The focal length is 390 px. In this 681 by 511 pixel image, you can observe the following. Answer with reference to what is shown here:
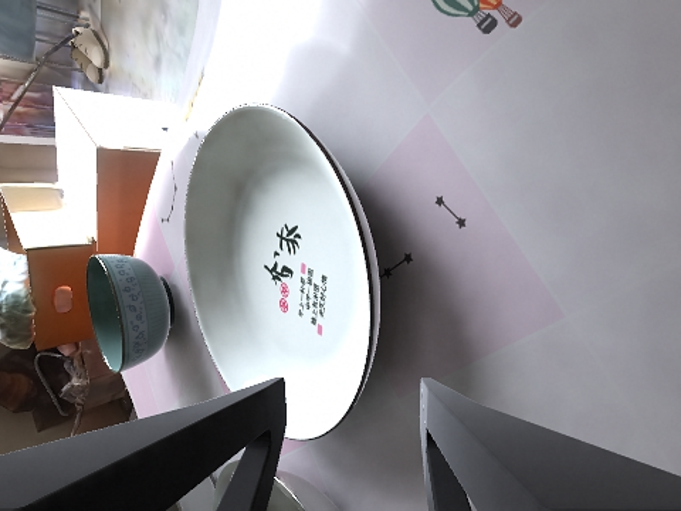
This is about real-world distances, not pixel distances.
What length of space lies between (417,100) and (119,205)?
36.44 inches

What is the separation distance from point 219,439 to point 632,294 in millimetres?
121

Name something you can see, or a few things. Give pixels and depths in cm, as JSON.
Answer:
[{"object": "white ceramic plate", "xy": [308, 327], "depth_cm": 22.7}, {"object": "green ceramic bowl", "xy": [134, 317], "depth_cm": 35.2}]

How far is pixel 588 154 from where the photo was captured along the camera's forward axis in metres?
0.120

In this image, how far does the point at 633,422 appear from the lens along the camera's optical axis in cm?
11.4

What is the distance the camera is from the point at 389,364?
19.1cm

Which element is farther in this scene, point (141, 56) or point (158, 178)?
point (141, 56)

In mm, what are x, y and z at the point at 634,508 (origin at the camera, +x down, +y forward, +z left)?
(21, 30, -25)

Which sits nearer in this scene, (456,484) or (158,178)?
(456,484)

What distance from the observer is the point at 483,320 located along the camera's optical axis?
0.488 feet

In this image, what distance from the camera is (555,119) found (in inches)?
4.95

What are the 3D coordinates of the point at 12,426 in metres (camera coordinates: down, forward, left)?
(0.630, 1.577, 1.195)

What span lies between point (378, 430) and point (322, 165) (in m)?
0.139

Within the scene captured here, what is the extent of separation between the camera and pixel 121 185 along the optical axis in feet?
2.964

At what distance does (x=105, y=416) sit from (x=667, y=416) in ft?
6.651

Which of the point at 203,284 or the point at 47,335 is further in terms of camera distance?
the point at 47,335

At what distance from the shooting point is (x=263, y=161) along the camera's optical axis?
23.2 cm

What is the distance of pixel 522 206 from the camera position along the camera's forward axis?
13.3 cm
